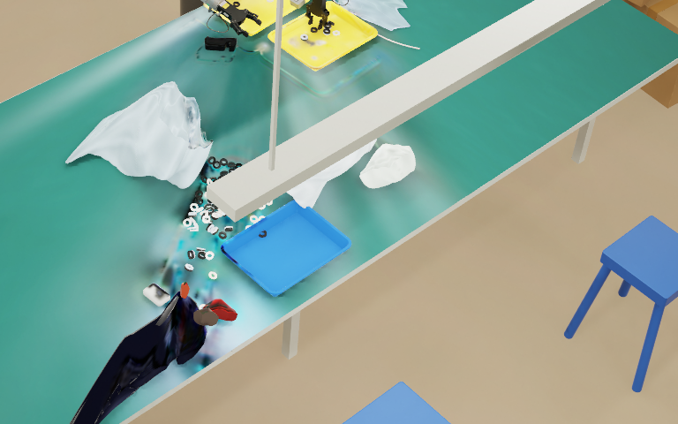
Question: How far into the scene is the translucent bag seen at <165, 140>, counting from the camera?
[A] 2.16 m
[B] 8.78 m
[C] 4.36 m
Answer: C

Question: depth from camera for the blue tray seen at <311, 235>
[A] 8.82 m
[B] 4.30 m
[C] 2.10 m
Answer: B

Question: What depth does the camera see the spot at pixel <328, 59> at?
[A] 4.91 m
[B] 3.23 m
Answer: A

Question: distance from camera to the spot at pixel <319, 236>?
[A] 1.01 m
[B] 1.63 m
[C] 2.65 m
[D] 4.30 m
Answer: D

